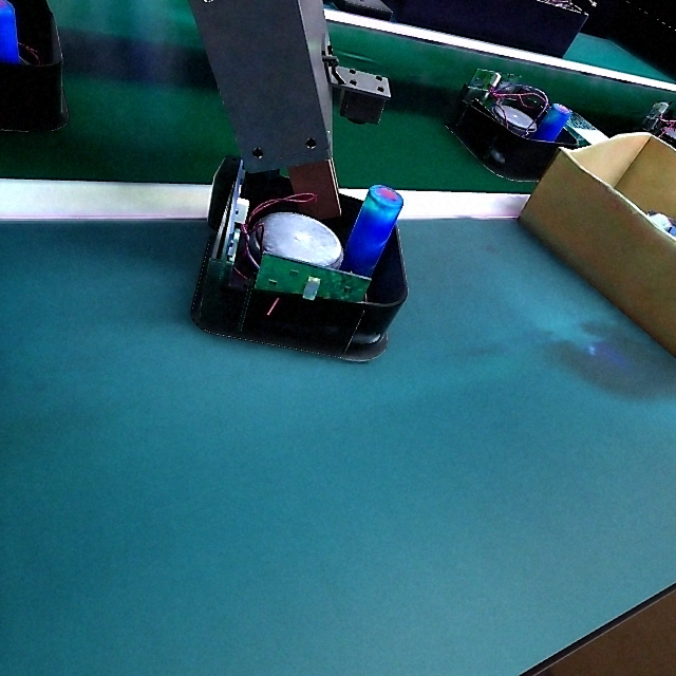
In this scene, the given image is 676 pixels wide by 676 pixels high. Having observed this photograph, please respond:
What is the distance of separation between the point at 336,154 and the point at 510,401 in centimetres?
28.7

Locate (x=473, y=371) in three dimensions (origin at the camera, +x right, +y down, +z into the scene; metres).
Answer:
(0.089, 0.022, 0.348)

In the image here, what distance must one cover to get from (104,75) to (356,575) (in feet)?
1.501

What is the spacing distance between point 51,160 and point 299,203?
0.175 metres

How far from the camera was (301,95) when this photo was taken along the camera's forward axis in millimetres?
239

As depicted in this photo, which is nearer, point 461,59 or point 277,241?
point 277,241

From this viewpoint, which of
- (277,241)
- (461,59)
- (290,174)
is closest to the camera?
(277,241)

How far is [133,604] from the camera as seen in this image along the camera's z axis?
0.654 ft

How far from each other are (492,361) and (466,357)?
20mm

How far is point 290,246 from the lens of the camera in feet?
1.014

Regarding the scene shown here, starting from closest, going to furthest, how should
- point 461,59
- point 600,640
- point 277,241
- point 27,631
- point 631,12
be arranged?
point 27,631
point 277,241
point 461,59
point 600,640
point 631,12

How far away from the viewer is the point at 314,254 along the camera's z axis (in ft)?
1.020

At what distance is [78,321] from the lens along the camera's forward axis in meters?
0.278

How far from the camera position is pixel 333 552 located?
236 millimetres

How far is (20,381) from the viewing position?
0.806 ft

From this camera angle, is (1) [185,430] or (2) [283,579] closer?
(2) [283,579]

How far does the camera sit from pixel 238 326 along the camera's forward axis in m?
0.300

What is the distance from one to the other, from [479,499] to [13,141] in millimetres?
380

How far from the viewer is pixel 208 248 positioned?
34.6 cm

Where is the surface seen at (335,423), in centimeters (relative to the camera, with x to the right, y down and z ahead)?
(-0.1, 4.6, 28.5)

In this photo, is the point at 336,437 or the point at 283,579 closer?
the point at 283,579

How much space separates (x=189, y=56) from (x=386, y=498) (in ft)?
1.621

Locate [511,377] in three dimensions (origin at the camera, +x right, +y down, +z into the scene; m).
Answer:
(0.116, 0.027, 0.355)
